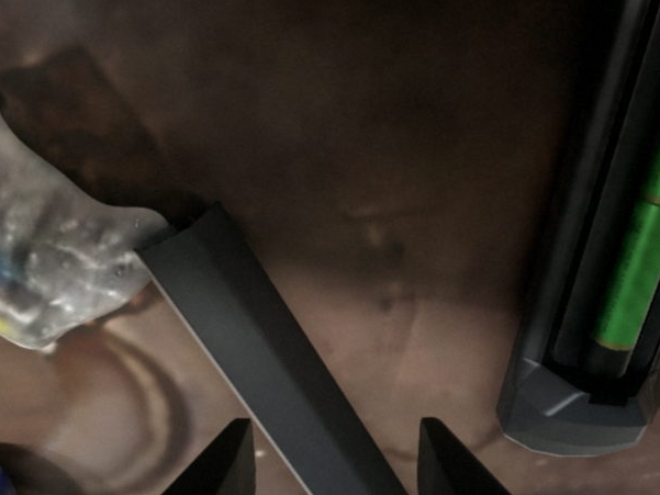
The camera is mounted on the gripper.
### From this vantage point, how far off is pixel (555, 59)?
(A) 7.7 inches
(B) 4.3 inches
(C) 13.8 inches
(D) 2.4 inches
(A) 7.7 inches

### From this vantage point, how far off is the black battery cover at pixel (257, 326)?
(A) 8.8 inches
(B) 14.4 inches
(A) 8.8 inches

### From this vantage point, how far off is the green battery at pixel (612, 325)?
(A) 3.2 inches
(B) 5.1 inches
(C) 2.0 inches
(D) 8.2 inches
(D) 8.2 inches

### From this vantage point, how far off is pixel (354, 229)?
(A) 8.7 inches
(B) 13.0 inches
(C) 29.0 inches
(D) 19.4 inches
(A) 8.7 inches

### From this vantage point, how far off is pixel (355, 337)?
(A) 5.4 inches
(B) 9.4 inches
(B) 9.4 inches

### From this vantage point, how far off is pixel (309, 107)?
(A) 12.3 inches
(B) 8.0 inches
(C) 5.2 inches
(B) 8.0 inches

